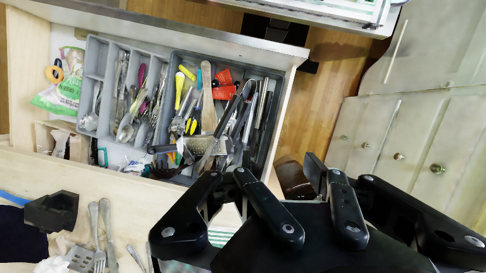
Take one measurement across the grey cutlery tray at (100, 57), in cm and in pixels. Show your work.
Actual span ≈ 30.7 cm
Edges: (115, 144), (128, 45)
Apparent span = √((128 - 115)² + (144 - 45)²) = 100 px
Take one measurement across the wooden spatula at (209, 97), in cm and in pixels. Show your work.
Actual span ≈ 20.3 cm
Edges: (209, 61), (209, 131)
Apparent span = 131 - 61 = 70 px
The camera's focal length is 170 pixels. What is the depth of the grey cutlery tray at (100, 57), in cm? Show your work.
Depth = focal length · actual span / apparent span = 170 · 30.7 / 100 = 52.2 cm
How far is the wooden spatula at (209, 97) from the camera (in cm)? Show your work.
Depth = focal length · actual span / apparent span = 170 · 20.3 / 70 = 49.3 cm
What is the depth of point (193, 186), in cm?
10.0
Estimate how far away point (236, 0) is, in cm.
48.1
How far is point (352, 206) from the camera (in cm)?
8.1
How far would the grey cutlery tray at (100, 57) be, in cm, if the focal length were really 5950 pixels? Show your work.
Depth = focal length · actual span / apparent span = 5950 · 30.7 / 100 = 1826.7 cm
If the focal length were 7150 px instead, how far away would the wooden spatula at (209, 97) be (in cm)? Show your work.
Depth = focal length · actual span / apparent span = 7150 · 20.3 / 70 = 2073.5 cm
